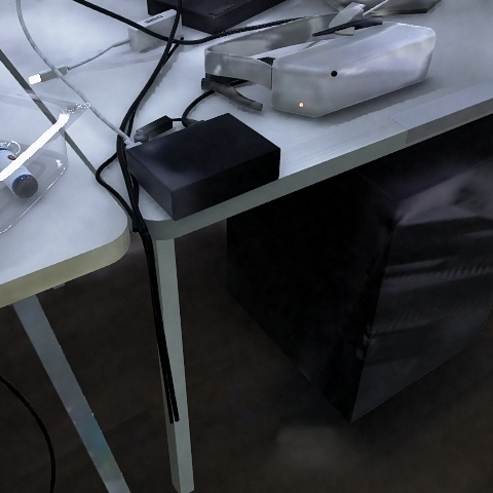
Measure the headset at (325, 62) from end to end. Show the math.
Actual span ≈ 27.9 cm
Edge pixels: (219, 94), (433, 30)
Apparent span = sqrt((433 - 219)^2 + (94 - 30)^2) = 223 px
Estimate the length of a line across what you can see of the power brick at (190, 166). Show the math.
Actual span ≈ 13.6 cm
Edge pixels: (139, 184), (268, 140)
Apparent span = sqrt((268 - 139)^2 + (184 - 140)^2) = 136 px
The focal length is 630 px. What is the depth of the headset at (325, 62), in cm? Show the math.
Distance = focal length * actual span / apparent span = 630 * 27.9 / 223 = 78.8 cm
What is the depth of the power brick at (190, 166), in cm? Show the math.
Distance = focal length * actual span / apparent span = 630 * 13.6 / 136 = 63.0 cm
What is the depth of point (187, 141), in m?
0.64
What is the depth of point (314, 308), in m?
1.20
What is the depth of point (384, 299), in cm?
103.7
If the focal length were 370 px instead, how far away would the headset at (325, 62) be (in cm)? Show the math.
Distance = focal length * actual span / apparent span = 370 * 27.9 / 223 = 46.3 cm
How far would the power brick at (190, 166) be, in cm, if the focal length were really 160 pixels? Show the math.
Distance = focal length * actual span / apparent span = 160 * 13.6 / 136 = 16.0 cm
